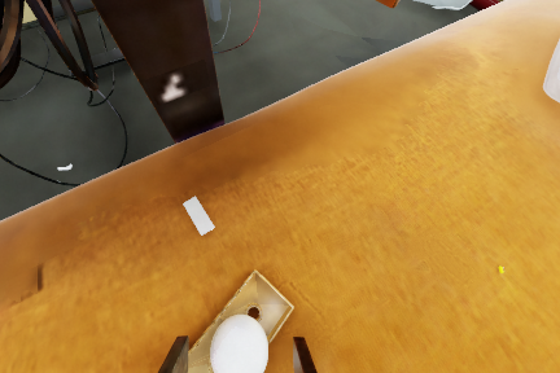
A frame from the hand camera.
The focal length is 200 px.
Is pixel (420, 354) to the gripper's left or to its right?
Looks like right.

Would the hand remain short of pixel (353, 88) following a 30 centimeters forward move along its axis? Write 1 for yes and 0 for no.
0

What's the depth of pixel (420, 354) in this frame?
Somewhere near 14.9 centimeters.

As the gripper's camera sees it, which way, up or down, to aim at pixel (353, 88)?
The gripper should go up.

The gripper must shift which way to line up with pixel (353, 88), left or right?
Right, as far as I can tell.

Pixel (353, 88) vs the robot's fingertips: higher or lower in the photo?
Pixel (353, 88) is higher in the photo.

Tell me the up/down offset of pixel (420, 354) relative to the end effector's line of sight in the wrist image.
Target offset 2.2 centimeters down.

